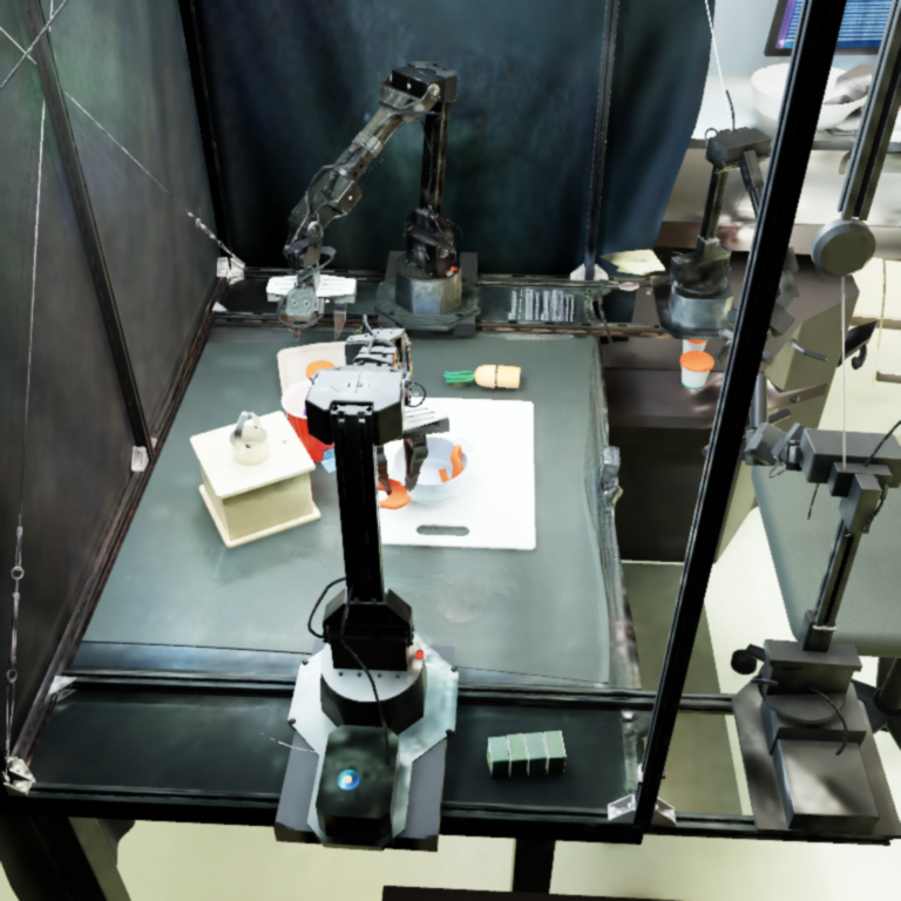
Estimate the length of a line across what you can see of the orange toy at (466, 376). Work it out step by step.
True span ≈ 9.5 cm
Edge pixels: (444, 376), (496, 376)
Apparent span = 496 - 444 = 52 px
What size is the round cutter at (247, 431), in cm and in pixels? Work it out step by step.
True span ≈ 8.3 cm
Edge pixels: (244, 411), (253, 465)
Apparent span = √((253 - 244)² + (465 - 411)²) = 55 px
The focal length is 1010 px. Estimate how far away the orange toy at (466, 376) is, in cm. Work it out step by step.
Distance = focal length · true span / apparent span = 1010 · 9.5 / 52 = 184.5 cm
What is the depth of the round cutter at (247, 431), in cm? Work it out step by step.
Distance = focal length · true span / apparent span = 1010 · 8.3 / 55 = 152.4 cm
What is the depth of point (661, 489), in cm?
237.7
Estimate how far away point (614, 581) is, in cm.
147.0
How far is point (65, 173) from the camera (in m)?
1.328
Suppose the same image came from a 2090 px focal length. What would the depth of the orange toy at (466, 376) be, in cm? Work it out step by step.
Distance = focal length · true span / apparent span = 2090 · 9.5 / 52 = 381.8 cm
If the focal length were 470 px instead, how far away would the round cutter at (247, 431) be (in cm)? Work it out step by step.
Distance = focal length · true span / apparent span = 470 · 8.3 / 55 = 70.9 cm
